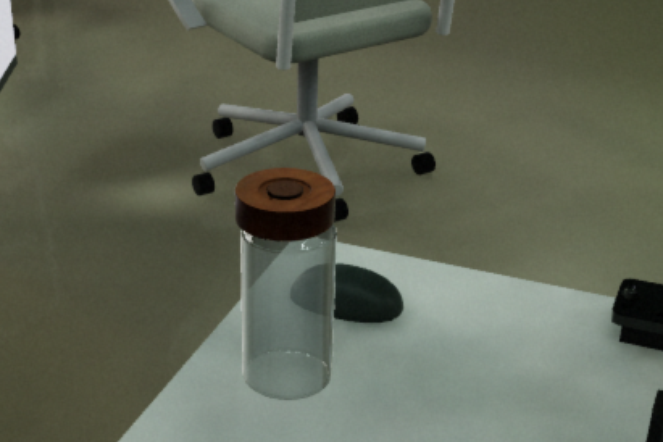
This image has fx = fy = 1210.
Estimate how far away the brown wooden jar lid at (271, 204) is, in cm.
93.2
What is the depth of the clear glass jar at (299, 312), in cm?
98.4
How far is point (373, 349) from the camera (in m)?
1.077
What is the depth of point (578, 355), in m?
1.062
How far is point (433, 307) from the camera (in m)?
1.136
